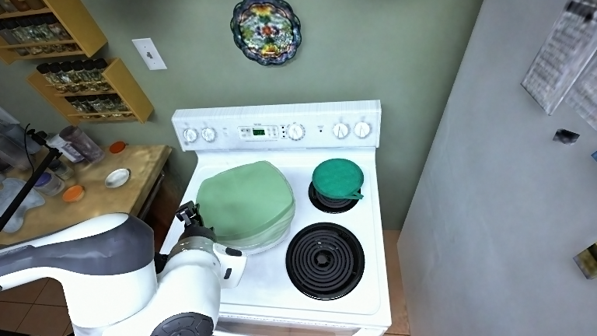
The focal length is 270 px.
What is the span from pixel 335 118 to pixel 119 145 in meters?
1.082

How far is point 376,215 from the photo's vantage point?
0.903 metres

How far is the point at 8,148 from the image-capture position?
4.032 ft

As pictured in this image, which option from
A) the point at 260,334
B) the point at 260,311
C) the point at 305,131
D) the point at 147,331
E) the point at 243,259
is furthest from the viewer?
the point at 260,334

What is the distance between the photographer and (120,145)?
1309 millimetres

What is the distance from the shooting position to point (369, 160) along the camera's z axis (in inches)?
41.52

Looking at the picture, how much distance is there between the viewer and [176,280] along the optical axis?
0.350m

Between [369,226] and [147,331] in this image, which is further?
[369,226]

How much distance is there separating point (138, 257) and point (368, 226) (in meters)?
0.713

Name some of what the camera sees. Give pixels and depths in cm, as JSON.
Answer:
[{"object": "large coil stove burner", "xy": [322, 278], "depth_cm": 79.5}, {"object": "large burner drip pan", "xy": [358, 258], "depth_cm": 83.4}, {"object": "small burner drip pan", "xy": [333, 210], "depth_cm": 93.8}, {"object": "green round disc", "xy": [337, 170], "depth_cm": 102.6}, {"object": "small white dish", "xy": [114, 182], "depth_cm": 117.2}]

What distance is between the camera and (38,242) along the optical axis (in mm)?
306

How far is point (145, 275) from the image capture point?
1.111ft

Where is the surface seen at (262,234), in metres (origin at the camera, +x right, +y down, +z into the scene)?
(-0.100, 0.184, 0.741)

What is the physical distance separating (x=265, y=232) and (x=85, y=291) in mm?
472

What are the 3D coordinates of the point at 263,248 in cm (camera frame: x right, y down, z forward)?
(-11.1, 25.8, 85.8)

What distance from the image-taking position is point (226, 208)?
2.416 ft

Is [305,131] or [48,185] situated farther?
[48,185]

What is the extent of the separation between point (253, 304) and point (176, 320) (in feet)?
1.750
